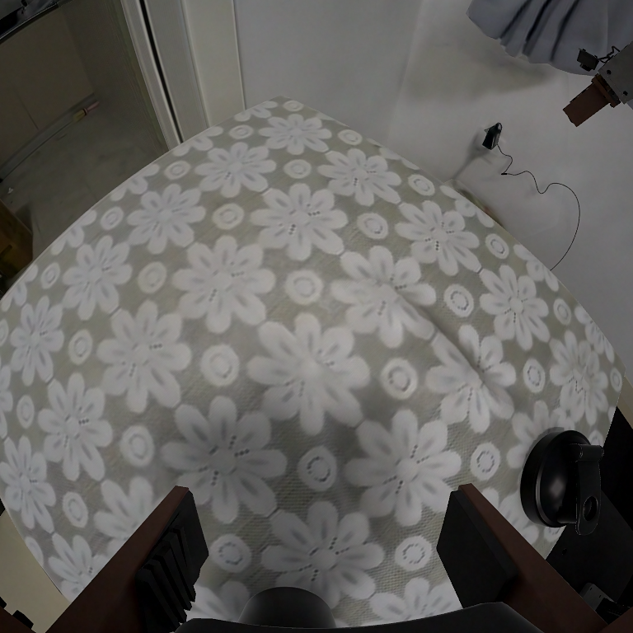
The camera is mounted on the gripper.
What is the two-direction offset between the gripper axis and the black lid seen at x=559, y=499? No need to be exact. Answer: 8 in right, then 4 in down.
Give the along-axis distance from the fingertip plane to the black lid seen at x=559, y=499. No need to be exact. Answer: About 3 in.
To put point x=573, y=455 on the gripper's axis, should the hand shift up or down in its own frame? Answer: Down.
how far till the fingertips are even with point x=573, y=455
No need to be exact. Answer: About 4 in.
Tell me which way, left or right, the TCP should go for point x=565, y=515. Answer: Right.
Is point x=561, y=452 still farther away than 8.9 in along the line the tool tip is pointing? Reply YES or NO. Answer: NO.
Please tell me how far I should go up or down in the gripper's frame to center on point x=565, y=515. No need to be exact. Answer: 4 in down.
